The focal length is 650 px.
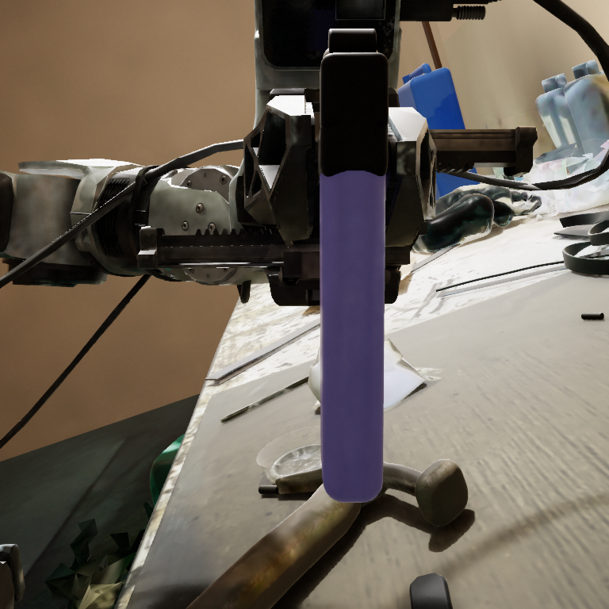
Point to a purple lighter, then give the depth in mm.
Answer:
(359, 81), 106 mm

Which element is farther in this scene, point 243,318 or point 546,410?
point 243,318

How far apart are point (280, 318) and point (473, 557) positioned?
2.614 feet

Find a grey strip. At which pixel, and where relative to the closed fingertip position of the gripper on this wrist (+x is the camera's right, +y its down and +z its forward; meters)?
(261, 352), offset (-0.065, 0.034, 0.780)

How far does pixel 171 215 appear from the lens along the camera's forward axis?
1.033 feet

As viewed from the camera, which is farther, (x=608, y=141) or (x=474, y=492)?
(x=608, y=141)

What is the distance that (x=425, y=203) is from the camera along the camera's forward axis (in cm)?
12.8

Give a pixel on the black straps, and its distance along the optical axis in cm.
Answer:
(572, 262), 65.7 cm

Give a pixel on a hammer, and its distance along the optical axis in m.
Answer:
[279, 553], 0.302 m

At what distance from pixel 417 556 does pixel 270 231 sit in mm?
187

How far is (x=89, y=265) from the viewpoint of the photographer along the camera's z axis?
0.38 m

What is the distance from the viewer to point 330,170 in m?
0.11

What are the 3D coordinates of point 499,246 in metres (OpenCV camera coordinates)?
(0.304, -0.091, 1.024)

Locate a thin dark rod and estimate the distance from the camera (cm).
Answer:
(239,412), 58.7 cm

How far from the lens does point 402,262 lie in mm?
192

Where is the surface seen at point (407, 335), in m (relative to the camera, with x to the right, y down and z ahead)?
(0.102, 0.031, 0.649)

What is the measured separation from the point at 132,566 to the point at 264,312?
757 millimetres

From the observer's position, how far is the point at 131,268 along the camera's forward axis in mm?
360

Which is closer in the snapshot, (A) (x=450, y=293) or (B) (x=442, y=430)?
(B) (x=442, y=430)

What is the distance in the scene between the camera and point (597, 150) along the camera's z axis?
1204mm

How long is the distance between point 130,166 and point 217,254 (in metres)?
0.20

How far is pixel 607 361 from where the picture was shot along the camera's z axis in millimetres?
432
